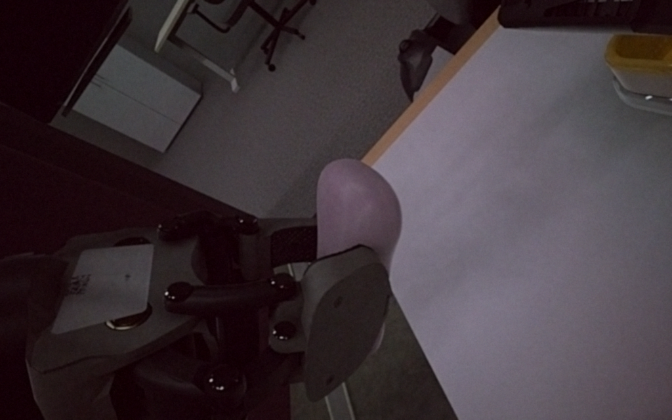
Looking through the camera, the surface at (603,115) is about 28.4 cm away.
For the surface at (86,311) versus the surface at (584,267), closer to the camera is the surface at (86,311).
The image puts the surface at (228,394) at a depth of 10.3 cm.
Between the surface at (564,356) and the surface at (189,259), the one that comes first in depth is the surface at (189,259).
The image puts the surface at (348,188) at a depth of 14.3 cm.
